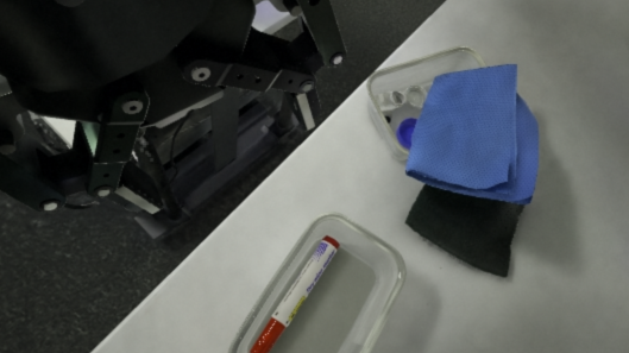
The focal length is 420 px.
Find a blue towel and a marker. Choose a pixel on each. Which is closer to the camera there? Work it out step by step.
Blue towel: pixel (480, 117), depth ≈ 49.5 cm
Marker: pixel (319, 264), depth ≈ 43.1 cm
Compare the depths: 43.1 < 49.5
Closer: marker
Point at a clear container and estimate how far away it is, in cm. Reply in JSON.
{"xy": [384, 82], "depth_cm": 51.6}
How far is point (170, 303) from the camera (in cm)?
40.1
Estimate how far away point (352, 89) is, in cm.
160.4
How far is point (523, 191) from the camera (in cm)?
42.1
